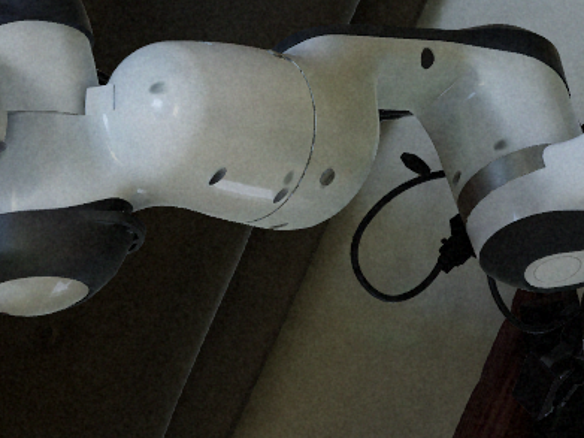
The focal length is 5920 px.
### What depth would a depth sensor at the camera report for the surface at column 560, row 428? [feet]
13.7 ft

### So how far away from us is the surface at column 53, row 366 in this picture? [feet]
14.5 ft

### What's the range from the camera to the surface at column 545, row 260? [feet]
12.7 ft

### Looking at this photo, what's the depth of the surface at column 47, row 53? [feet]
12.0 ft

### Say the depth of the surface at column 460, row 227. [feet]
13.2 ft

### Please estimate how far the surface at column 329, row 39 lies from the surface at column 384, row 434. [feet]
2.1 ft

### How far is it from the surface at column 560, row 428 over to the surface at column 47, row 53? [feet]
2.1 ft

